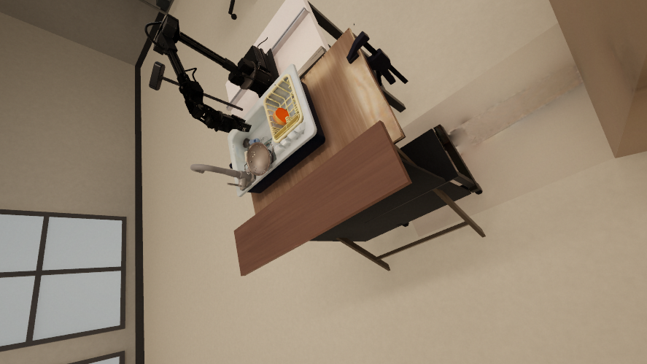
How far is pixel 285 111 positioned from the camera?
90.1 centimetres

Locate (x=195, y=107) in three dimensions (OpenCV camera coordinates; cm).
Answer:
(-35.0, -20.4, 75.0)

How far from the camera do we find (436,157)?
1000 millimetres

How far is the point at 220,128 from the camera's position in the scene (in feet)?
2.72

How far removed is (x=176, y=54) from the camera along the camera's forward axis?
792 mm

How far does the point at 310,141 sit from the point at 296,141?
40mm

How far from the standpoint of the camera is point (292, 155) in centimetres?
82.3

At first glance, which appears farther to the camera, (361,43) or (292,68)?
(292,68)

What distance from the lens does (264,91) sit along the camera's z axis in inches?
41.83

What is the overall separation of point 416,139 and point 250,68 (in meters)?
0.65

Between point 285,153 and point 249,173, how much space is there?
161 millimetres

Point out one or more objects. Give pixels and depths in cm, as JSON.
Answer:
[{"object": "yellow dish rack", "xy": [289, 128], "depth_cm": 80.7}, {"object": "metal colander", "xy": [262, 163], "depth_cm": 87.3}, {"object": "pale blue sink", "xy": [299, 150], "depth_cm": 80.9}]

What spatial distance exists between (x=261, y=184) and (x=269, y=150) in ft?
0.43

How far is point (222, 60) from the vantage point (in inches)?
37.11

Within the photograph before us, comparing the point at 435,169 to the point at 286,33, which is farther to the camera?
the point at 286,33

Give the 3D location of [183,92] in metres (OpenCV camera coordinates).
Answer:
(-0.391, -0.251, 0.764)

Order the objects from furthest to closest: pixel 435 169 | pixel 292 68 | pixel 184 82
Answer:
pixel 435 169, pixel 292 68, pixel 184 82

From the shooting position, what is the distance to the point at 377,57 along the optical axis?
2.710ft
